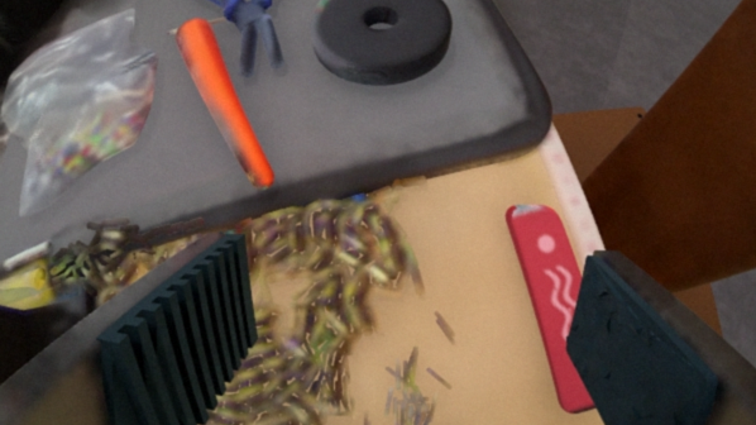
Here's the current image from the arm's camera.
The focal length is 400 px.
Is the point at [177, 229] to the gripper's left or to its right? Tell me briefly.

My answer: left.

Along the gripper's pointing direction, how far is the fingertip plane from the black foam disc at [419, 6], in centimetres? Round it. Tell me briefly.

Roughly 11 cm.

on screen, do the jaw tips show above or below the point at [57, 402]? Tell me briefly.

The jaw tips appear above the point at [57, 402] in the picture.

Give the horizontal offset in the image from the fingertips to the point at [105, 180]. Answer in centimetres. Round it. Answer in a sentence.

My estimate is 14 cm left.

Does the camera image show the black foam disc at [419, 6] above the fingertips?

Yes.

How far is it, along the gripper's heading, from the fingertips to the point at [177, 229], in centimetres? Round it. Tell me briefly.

6 cm ahead.

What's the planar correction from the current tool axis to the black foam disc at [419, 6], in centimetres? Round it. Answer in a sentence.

Slide 0 cm right and 8 cm up.

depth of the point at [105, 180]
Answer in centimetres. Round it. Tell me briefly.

15 cm, roughly.

